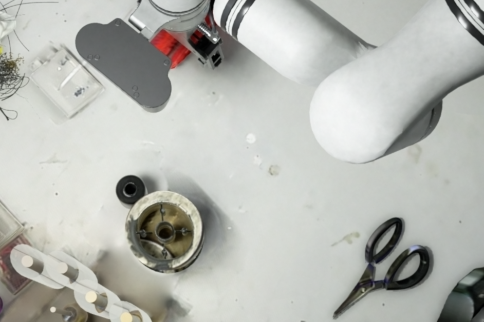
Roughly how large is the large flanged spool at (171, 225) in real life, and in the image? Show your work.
True size ≈ 7.4 cm
Edges: (136, 257), (195, 206)
Size in the image = √((195 − 136)² + (257 − 206)²) = 78 px
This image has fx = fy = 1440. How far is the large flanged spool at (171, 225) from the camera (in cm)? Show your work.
Depth = focal length × true size ÷ size in the image = 1440 × 7.4 ÷ 78 = 136.6 cm
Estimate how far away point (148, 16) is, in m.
1.251
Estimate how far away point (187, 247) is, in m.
1.434
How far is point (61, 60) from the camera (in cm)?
146.2
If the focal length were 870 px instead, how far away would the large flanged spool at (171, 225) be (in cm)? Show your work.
Depth = focal length × true size ÷ size in the image = 870 × 7.4 ÷ 78 = 82.5 cm
